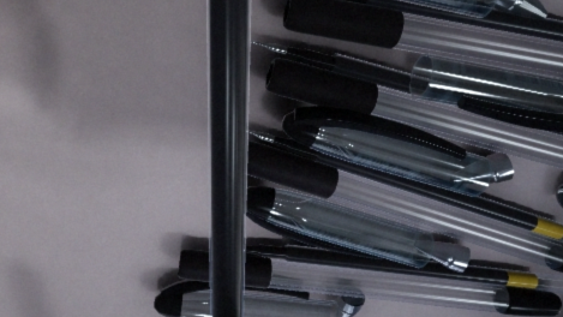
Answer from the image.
Prompt: depth from camera for the black ink refill located at x=227, y=97
Give it in centimeters. Use a full sentence.
Response: The depth of the black ink refill located at x=227, y=97 is 6.9 centimeters.

Prompt: Estimate the distance from the camera to the point at x=280, y=227. Give it in centimeters. Use a full sentence.
Response: The image puts the point at x=280, y=227 at a depth of 15.9 centimeters.

Prompt: How far does the camera sit from the point at x=405, y=139 in centimeters? Use a full sentence.
Response: In camera coordinates, the point at x=405, y=139 has a depth of 14.6 centimeters.

Prompt: How do the point at x=534, y=311 and the point at x=191, y=90 compare, which is closer to the camera? Use a full sentence.
Response: Out of the point at x=534, y=311 and the point at x=191, y=90, closest to the camera is the point at x=191, y=90.

Prompt: Can you tell how far the point at x=105, y=37 is from the camera in centimeters? Use a full sentence.
Response: The point at x=105, y=37 sits 13.8 centimeters from the camera.

Prompt: How far back from the lens is the point at x=83, y=96 in centimeters? Use a full sentence.
Response: From the lens, the point at x=83, y=96 is about 14.3 centimeters away.

